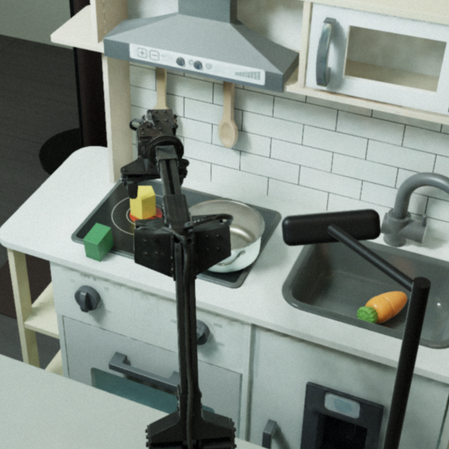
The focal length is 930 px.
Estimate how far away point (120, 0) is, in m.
1.38
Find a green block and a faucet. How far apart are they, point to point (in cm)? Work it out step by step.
Green block: pixel (95, 240), depth ≈ 133.9 cm
Faucet: pixel (422, 177), depth ≈ 128.8 cm
Offset in the image plane ≈ 46.7 cm
Depth offset = 133.9 - 128.8 = 5.1 cm
Total distance = √(offset in the image plane² + depth offset²) = √(46.7² + 5.1²) = 47.0 cm
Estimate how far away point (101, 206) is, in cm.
146.3
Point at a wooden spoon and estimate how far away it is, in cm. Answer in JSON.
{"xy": [226, 130], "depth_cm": 142.8}
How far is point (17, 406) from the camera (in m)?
1.29
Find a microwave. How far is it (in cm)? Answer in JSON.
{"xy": [396, 71], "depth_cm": 117.8}
